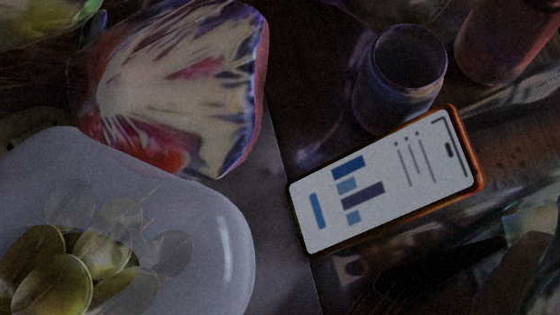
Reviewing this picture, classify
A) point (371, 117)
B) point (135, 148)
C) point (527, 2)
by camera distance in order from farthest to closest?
point (371, 117) > point (135, 148) > point (527, 2)

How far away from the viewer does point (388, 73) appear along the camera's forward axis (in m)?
0.699

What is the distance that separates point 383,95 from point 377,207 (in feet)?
0.314

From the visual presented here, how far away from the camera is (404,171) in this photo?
1.890 ft

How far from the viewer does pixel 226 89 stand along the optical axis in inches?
24.17

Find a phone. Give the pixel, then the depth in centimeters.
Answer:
(343, 198), 60.6 centimeters

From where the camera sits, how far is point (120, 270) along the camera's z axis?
59.2cm

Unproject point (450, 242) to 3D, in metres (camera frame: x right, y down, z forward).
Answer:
(0.156, 0.078, 0.647)

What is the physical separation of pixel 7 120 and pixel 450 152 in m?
0.396

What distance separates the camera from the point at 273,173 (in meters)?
0.653

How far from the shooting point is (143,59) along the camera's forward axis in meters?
0.600

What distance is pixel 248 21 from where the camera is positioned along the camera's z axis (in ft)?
2.015

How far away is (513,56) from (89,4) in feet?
1.271

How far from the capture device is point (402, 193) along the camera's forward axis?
575 millimetres

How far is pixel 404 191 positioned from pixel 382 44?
0.143m

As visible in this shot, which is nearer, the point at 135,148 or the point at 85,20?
the point at 135,148

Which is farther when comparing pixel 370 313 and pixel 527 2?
pixel 370 313

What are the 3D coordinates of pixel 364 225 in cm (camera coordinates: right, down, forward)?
(7.1, 5.7, 59.2)

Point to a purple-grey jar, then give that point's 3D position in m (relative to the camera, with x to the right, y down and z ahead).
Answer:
(417,65), at (0.130, -0.086, 0.664)
